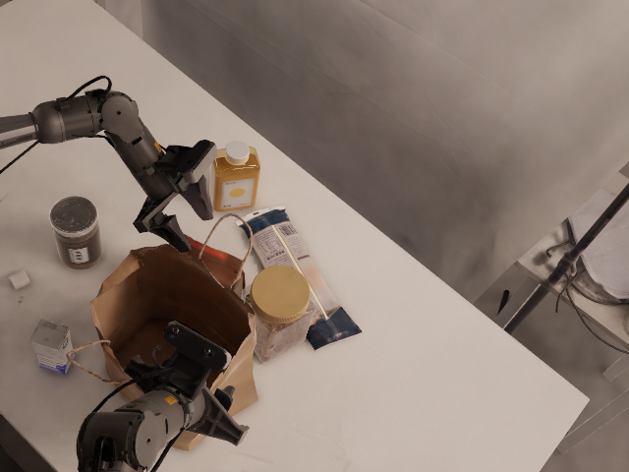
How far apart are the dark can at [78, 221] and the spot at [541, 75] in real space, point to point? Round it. Estimated: 3 feet.
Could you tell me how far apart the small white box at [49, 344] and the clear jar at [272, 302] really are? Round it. They're about 1 foot apart.
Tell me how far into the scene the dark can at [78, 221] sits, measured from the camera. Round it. 4 feet or so.
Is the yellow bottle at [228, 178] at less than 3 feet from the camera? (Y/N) N
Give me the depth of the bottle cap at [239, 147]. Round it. 4 feet from the camera.
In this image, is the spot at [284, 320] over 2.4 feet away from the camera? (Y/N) Y
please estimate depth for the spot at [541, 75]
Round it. I'd say 5 feet.
